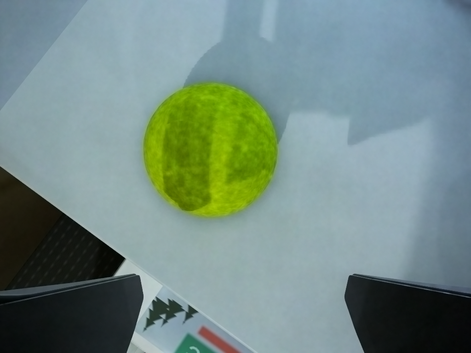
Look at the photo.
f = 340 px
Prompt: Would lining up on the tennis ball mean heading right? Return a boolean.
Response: False

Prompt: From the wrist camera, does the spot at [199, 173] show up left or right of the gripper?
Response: Looks like left.

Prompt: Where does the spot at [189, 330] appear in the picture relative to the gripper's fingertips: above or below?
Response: The spot at [189, 330] appears below the gripper's fingertips in the picture.

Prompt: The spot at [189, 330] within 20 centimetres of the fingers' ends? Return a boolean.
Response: False

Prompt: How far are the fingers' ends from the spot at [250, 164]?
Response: 4.9 centimetres away.

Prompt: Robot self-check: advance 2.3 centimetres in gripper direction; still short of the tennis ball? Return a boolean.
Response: True

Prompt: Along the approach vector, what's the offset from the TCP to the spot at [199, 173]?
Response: 3.6 centimetres along the approach axis.

